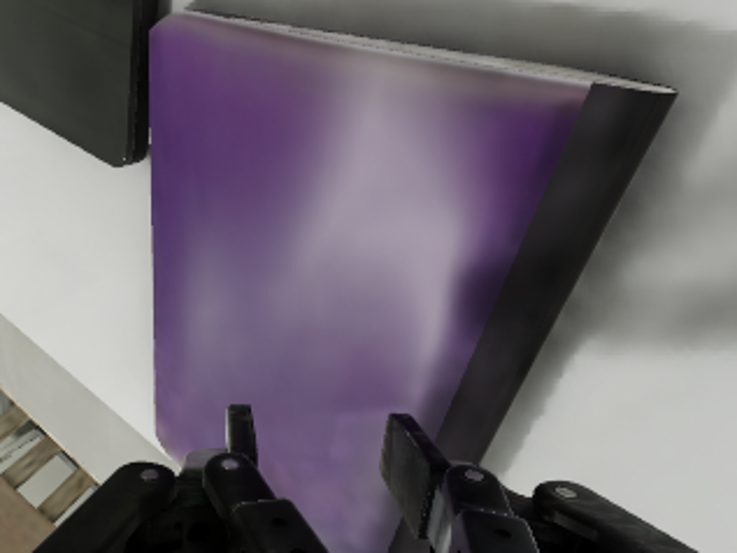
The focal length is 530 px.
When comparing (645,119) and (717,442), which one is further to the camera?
(717,442)

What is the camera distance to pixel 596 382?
20.6cm

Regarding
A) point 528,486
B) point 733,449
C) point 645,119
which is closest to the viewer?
point 645,119

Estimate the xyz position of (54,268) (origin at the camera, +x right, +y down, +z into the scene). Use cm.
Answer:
(-21.7, -0.8, 33.5)

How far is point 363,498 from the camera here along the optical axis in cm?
24.3

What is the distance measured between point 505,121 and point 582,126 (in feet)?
0.06

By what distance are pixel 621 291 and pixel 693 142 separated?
4.3 centimetres

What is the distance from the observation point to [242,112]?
0.693ft

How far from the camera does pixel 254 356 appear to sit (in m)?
0.25

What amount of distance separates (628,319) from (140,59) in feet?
0.70

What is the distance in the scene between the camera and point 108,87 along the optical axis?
24.0 cm

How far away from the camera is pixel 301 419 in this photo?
251 mm

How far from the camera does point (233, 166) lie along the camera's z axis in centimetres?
22.2

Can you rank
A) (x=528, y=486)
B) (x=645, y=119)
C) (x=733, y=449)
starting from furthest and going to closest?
(x=528, y=486) → (x=733, y=449) → (x=645, y=119)

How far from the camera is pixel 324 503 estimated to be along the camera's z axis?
260 millimetres

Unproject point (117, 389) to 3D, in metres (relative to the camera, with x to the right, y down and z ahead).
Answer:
(-0.182, 0.080, 0.349)

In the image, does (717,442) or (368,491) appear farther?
(368,491)

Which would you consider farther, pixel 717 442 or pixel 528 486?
pixel 528 486

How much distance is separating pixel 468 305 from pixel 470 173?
4.1 cm

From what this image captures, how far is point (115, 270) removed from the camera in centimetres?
30.6

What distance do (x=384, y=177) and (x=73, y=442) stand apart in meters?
0.40

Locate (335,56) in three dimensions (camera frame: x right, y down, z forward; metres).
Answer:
(-0.014, -0.065, 0.183)

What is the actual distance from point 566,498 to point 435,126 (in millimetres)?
107
